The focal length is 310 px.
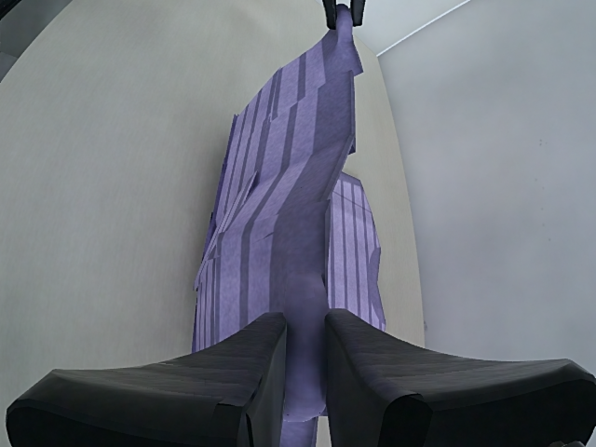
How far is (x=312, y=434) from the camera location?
0.084 metres

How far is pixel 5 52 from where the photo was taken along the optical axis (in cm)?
66.6

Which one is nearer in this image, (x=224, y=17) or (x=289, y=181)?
(x=289, y=181)

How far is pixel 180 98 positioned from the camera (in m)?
0.311

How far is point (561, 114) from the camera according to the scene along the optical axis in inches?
16.19

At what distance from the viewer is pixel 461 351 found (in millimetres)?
461

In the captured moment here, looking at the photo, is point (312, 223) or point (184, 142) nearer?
point (312, 223)

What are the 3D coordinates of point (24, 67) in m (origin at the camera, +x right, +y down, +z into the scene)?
(-0.262, -0.149, 0.186)

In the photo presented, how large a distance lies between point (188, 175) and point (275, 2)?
491 mm

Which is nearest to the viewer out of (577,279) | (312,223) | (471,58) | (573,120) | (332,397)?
(332,397)

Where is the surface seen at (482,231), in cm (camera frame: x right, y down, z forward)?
(34.0, 1.5, 49.9)

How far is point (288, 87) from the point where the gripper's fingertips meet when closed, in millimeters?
199

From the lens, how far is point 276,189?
0.551 ft

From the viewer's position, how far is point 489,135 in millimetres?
531

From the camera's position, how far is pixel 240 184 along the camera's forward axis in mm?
230

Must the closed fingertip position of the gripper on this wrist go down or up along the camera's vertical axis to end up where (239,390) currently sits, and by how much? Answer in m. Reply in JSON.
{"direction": "up", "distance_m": 0.018}

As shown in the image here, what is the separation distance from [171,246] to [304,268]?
0.202m

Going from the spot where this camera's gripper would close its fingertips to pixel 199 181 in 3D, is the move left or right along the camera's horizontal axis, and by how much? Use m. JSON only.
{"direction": "left", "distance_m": 0.101}

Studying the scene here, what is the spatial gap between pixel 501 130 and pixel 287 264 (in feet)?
2.028

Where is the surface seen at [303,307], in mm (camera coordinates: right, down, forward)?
(1, 21, 74)

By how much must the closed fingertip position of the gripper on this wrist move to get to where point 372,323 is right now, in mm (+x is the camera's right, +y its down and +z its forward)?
(103, 108, 329)

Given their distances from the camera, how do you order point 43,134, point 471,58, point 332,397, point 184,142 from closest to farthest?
point 332,397
point 43,134
point 184,142
point 471,58

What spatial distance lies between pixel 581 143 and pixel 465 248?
0.306 metres

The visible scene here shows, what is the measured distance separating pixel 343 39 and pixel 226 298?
183 millimetres

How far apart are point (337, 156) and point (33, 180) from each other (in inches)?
9.28

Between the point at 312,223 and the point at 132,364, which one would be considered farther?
the point at 132,364

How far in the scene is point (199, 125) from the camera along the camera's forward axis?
32.0cm
